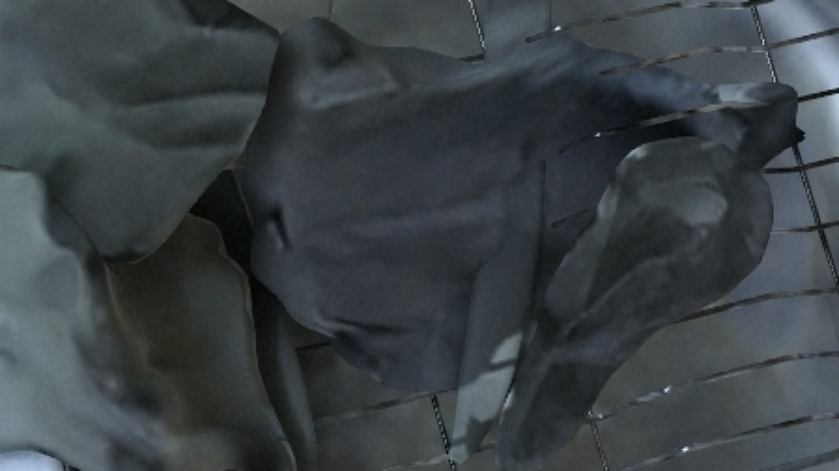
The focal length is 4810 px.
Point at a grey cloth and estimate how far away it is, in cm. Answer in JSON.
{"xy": [331, 157], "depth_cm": 180.3}
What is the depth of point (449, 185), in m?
1.826
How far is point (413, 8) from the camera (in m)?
1.948
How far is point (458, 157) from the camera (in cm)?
182.8
